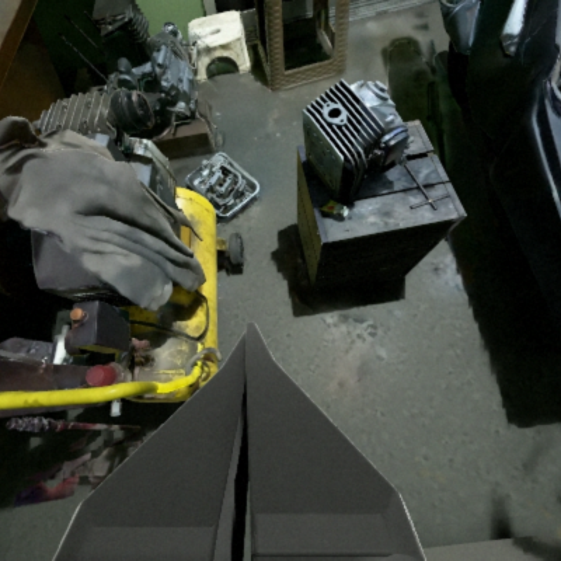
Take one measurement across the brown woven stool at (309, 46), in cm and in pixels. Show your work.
Physical size: about 40.1 cm
Edges: (258, 46), (347, 46)
Size in pixels = 347 - 258 = 89 px
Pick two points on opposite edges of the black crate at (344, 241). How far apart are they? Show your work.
Physical size: about 38.1 cm
Edges: (297, 222), (452, 188)
Size in pixels = sqrt((452 - 297)^2 + (222 - 188)^2) = 159 px
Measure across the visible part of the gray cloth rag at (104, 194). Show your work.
Physical size: about 15.0 cm
Edges: (68, 249), (127, 162)
Size in pixels = sqrt((127 - 68)^2 + (249 - 162)^2) = 105 px
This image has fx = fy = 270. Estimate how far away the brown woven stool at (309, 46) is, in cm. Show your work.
Distance from the camera = focal length * physical size / size in pixels = 270 * 40.1 / 89 = 121.7 cm
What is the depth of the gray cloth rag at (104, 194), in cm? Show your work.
Distance from the camera = focal length * physical size / size in pixels = 270 * 15.0 / 105 = 38.6 cm
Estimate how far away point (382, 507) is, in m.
0.032
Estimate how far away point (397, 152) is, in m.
0.505
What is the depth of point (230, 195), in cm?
92.7
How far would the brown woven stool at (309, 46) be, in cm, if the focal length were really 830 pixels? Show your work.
Distance from the camera = focal length * physical size / size in pixels = 830 * 40.1 / 89 = 374.0 cm
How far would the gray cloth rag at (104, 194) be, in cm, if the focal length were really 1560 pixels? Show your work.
Distance from the camera = focal length * physical size / size in pixels = 1560 * 15.0 / 105 = 222.9 cm
